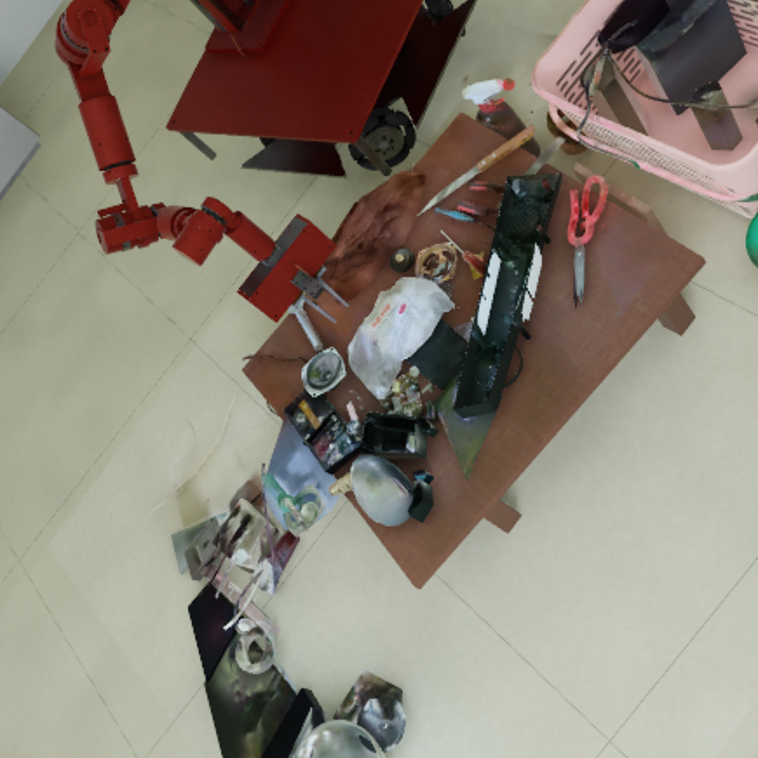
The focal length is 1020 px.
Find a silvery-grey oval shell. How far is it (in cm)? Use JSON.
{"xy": [387, 506], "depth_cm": 156.8}
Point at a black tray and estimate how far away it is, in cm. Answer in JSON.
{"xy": [345, 445], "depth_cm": 174.4}
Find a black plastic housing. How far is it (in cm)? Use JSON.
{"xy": [520, 239], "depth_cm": 169.9}
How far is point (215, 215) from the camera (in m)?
1.536
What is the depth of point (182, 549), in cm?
207.3
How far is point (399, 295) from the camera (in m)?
1.759
